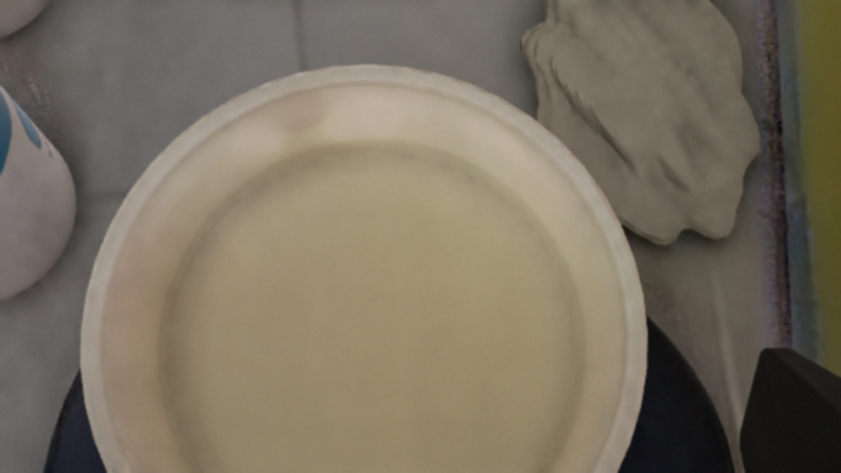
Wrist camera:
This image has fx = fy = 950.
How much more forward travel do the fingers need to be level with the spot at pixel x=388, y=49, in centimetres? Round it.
roughly 16cm
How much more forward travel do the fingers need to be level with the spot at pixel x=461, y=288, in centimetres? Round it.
roughly 4cm
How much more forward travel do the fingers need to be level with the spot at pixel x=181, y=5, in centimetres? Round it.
roughly 17cm
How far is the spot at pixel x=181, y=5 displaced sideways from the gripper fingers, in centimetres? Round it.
left: 6cm
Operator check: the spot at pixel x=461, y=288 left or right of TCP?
right
